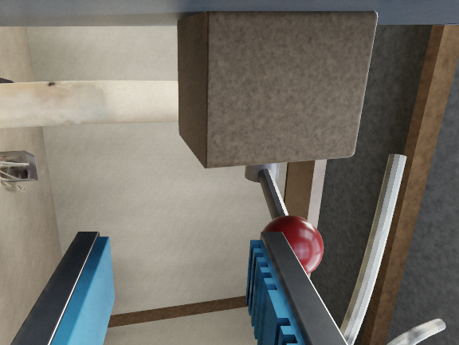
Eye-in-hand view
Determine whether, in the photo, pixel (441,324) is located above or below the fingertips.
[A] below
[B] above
A
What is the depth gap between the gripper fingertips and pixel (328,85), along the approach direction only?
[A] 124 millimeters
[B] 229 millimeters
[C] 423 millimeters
A
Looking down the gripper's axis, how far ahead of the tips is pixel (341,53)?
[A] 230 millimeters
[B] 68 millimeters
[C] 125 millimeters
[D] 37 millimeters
C
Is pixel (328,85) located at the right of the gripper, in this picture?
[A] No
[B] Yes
B
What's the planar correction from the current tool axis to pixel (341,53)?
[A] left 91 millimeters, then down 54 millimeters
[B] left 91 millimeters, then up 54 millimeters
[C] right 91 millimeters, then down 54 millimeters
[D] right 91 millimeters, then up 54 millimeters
D
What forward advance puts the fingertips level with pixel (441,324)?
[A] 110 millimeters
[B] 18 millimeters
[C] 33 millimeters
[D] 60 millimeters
A
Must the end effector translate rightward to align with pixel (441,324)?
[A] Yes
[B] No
A
